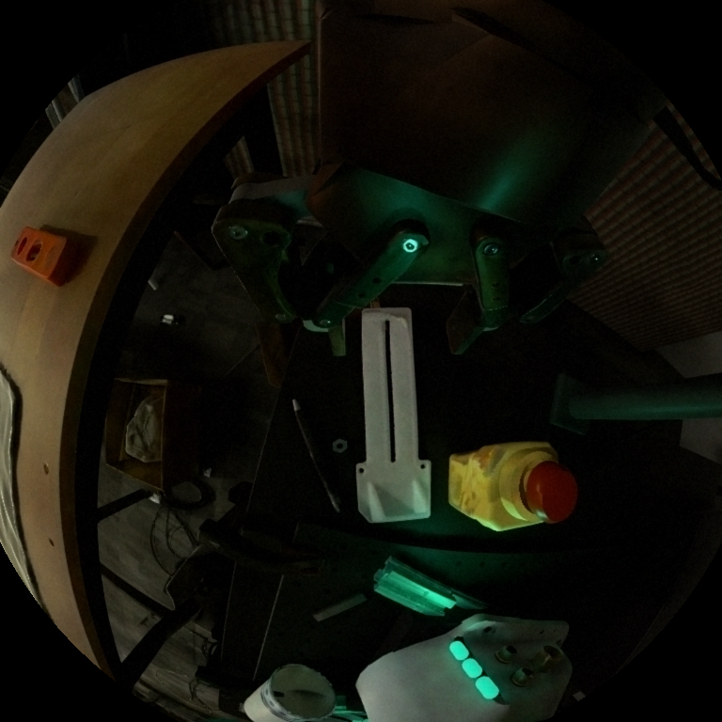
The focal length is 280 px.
In this photo, of the spot at (236, 118) and the paper cup at (310, 672), the one closer to the camera is the paper cup at (310, 672).
In this photo, of the spot at (409, 252) and the stylus at (318, 464), the one closer to the camera is the spot at (409, 252).
In this photo, of the spot at (179, 454) and the spot at (547, 596), the one closer to the camera is the spot at (547, 596).
In this photo, of the spot at (234, 312) and the white bracket at (377, 503), the one closer to the camera is the white bracket at (377, 503).
In this photo, of the spot at (411, 531) and the spot at (586, 360), the one closer to the camera is the spot at (411, 531).
From where the picture was taken, the small rectangular bar at (359, 597) is about 17.1 cm away.
The real-world distance between the white bracket at (377, 503) and the small rectangular bar at (359, 597) is approximately 8.9 cm.
The vector from the spot at (547, 596) to the stylus at (318, 464) has a length of 30.2 cm.
